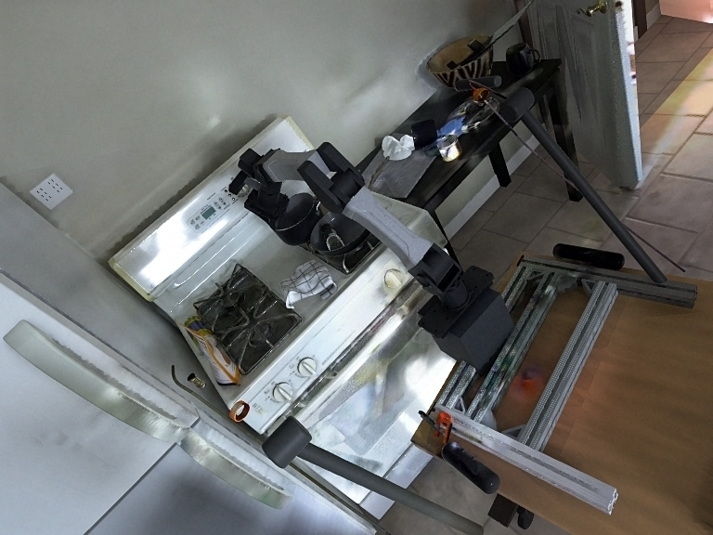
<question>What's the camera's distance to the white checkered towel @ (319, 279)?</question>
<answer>4.2 ft</answer>
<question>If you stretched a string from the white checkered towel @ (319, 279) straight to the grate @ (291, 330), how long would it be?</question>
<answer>0.5 ft</answer>
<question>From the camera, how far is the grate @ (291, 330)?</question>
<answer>4.1 ft</answer>
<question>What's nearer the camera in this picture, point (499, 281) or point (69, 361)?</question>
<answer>point (69, 361)</answer>
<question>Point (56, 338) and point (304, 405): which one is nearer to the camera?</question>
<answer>point (56, 338)</answer>
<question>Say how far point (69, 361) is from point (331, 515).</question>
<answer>3.1 ft</answer>
